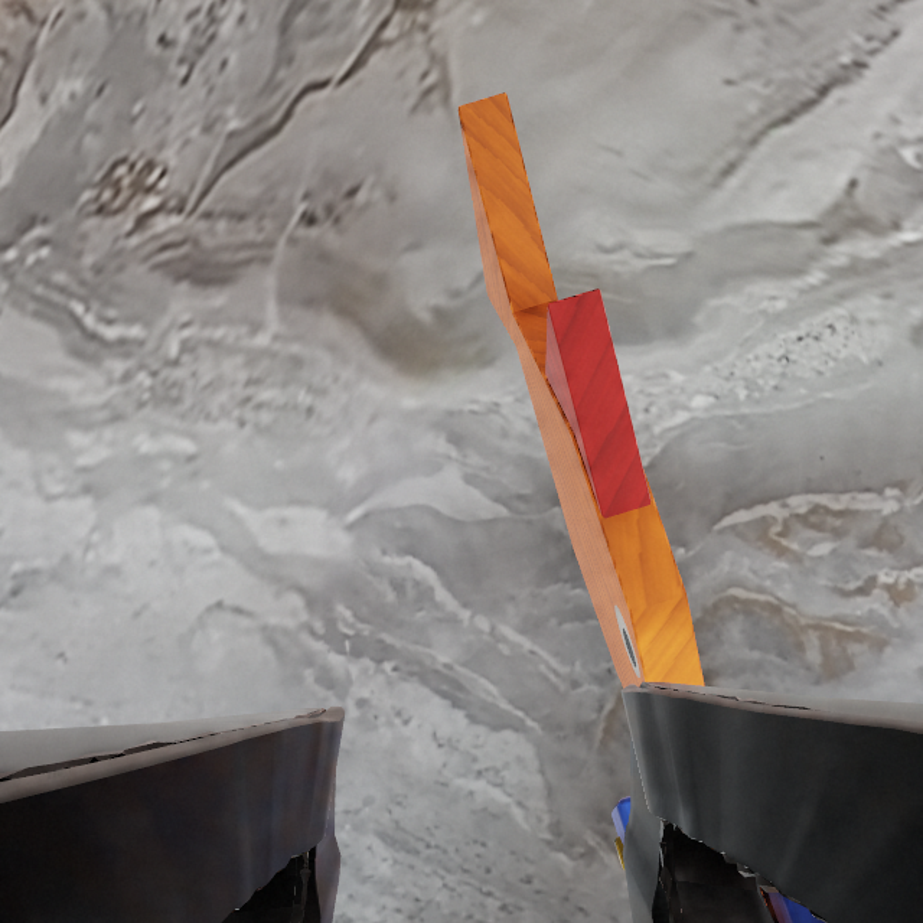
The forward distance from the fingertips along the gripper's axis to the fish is 5 cm.
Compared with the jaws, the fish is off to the right.
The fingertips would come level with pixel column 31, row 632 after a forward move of 15 cm.
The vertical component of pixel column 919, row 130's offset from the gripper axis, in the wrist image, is 8 cm up.
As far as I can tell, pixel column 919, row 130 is 28 cm from the camera.
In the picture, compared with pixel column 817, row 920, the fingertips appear higher.
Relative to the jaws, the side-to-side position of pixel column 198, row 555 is 6 cm to the left.
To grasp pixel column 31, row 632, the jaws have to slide left.
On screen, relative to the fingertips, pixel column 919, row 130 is higher.
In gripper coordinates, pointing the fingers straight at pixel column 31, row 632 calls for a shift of 10 cm to the left and 4 cm down.
